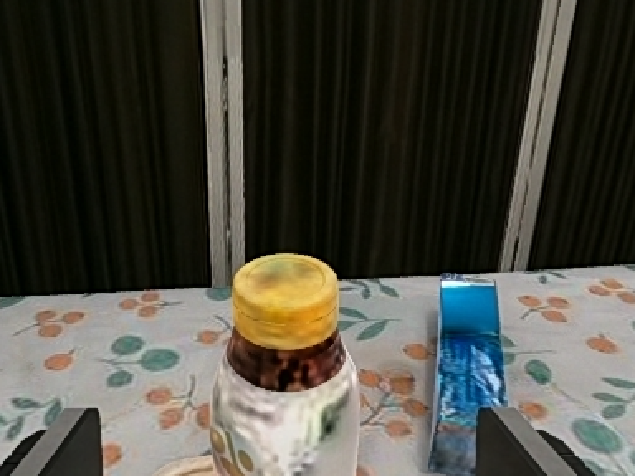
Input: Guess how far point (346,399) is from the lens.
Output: Roughly 233 millimetres
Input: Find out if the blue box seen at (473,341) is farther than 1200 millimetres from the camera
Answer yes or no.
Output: No
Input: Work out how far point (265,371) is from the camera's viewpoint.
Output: Roughly 220 millimetres
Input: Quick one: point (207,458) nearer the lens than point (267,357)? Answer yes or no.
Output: No
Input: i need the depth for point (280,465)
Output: Roughly 227 millimetres
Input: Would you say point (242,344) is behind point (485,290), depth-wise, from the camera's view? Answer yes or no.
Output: No
